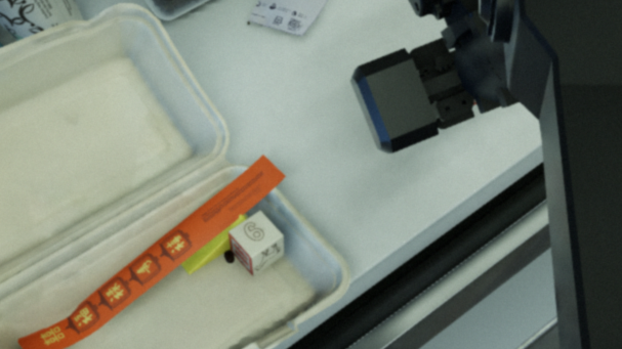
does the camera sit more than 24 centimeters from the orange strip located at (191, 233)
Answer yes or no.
Yes

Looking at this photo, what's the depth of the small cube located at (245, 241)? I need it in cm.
50.9

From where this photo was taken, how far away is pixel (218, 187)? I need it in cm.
54.5

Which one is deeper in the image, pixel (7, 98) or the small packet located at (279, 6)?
small packet located at (279, 6)

